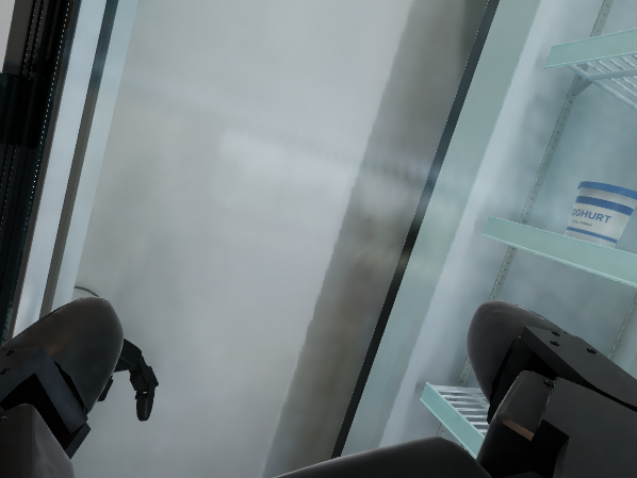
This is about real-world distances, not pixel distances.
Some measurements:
The straight-line distance between pixel <9, 428> and pixel <14, 355> is 22 millimeters.
The picture puts pixel <14, 355> at a depth of 85 millimeters.
Pixel <26, 22> lies at roughly 249 millimeters from the camera.
